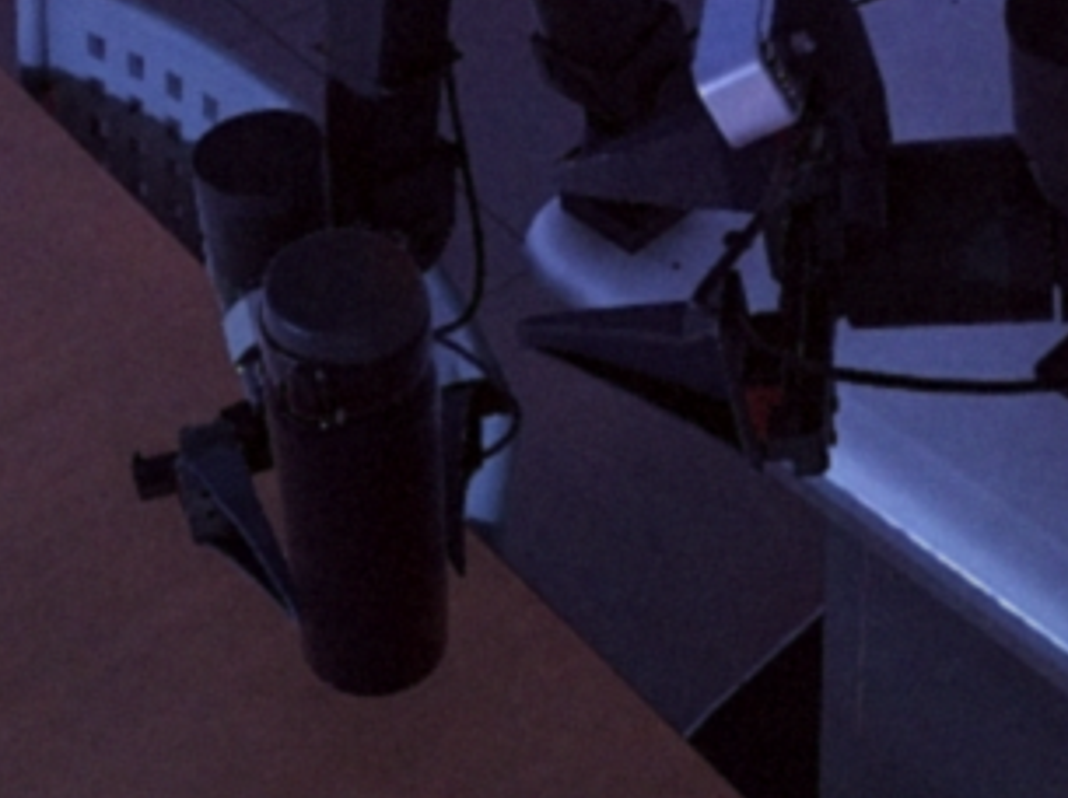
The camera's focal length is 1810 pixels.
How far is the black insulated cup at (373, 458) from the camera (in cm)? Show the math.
Actual size ≈ 6.4 cm
Endpoints: (273, 469), (440, 451)
Size in the image = √((440 - 273)² + (469 - 451)²) = 168 px
Depth = focal length × actual size / size in the image = 1810 × 6.4 / 168 = 69.0 cm
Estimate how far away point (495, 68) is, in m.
2.425
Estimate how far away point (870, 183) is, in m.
0.511
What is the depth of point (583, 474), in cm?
190.7
